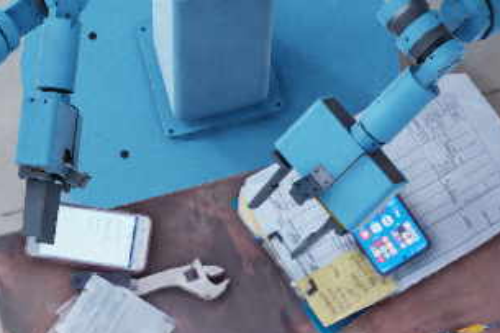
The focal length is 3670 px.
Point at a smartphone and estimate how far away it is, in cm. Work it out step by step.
Position in the image: (112, 245)
Endpoints: (84, 267), (93, 206)
Size in pixels = sqrt((93 - 84)^2 + (267 - 206)^2) = 62 px
Physical size ≈ 7.9 cm
Depth = focal length * physical size / size in pixels = 3670 * 7.9 / 62 = 467.6 cm
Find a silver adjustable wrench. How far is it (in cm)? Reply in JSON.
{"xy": [177, 278], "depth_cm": 459.0}
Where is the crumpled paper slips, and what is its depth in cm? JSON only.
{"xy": [135, 317], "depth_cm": 458.1}
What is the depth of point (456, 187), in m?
4.617
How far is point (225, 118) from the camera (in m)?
5.340
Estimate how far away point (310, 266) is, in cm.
460.1
